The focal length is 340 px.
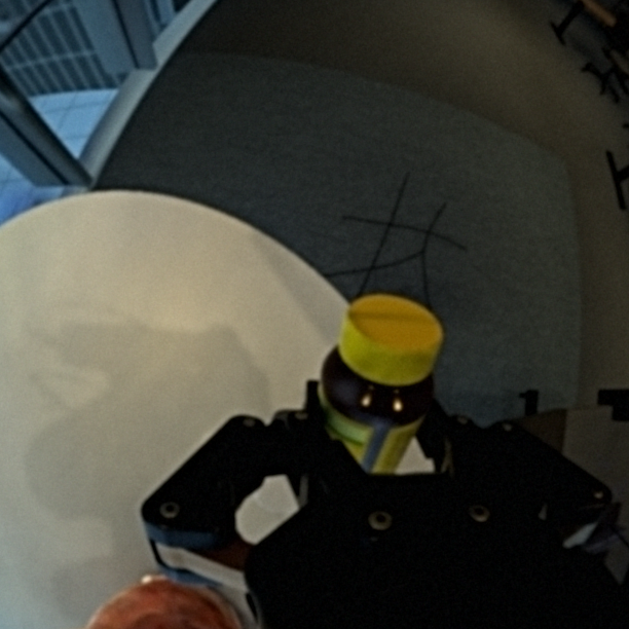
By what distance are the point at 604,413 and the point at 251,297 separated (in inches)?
25.45

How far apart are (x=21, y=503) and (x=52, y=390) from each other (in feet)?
0.591

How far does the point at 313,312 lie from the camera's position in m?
0.349

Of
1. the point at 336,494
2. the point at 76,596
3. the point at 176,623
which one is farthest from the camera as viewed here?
the point at 76,596

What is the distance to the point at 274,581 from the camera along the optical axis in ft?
0.173

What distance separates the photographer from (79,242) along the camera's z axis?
1.101 ft

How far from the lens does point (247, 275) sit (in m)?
0.348

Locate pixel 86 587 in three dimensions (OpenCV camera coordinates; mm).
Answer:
(-296, 355, 264)

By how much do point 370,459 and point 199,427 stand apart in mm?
238

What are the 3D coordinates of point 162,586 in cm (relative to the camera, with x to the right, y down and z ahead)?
(-15.7, 28.2, 24.5)

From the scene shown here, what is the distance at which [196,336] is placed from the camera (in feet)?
1.094

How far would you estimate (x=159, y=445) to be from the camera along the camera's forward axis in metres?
0.311

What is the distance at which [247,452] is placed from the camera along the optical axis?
106 millimetres

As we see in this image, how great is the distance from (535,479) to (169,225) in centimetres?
38.8

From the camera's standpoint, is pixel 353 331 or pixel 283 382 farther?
pixel 283 382

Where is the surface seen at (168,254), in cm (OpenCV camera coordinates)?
(-16.1, -6.7, 34.4)

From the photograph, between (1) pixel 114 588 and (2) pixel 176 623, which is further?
(1) pixel 114 588

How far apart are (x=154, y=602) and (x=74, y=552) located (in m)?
0.159

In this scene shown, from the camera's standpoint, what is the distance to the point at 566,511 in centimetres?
6.7

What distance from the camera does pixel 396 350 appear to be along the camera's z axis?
110 mm

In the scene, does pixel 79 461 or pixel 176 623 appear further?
pixel 79 461

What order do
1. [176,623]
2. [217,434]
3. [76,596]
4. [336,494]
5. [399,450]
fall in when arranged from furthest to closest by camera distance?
[76,596] → [176,623] → [399,450] → [217,434] → [336,494]

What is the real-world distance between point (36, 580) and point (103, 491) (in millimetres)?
237
